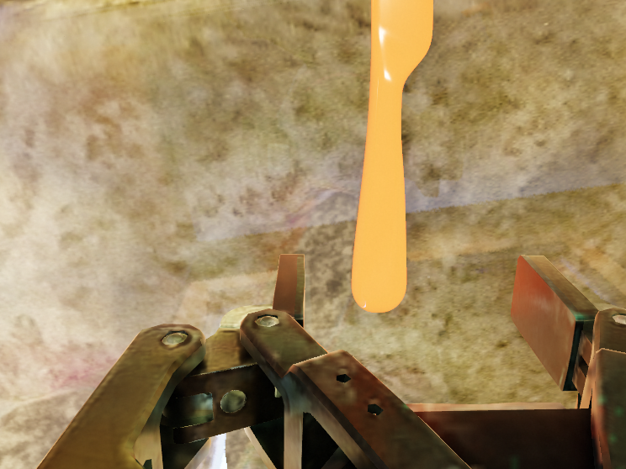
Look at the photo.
From the viewpoint of this photo, the surface at (125, 416) is 9.2cm away.
In the depth comparison of the surface at (311, 389) and the surface at (232, 368), the closer one is the surface at (311, 389).
As for the surface at (569, 288) and the surface at (182, 328), the farther away is the surface at (569, 288).
The surface at (289, 329) appears at a camera distance of 11.6cm.
Between the surface at (232, 368) and the surface at (125, 416), the distance is 2.6cm.
Judging by eye, the surface at (365, 420) is 8.4cm from the camera.
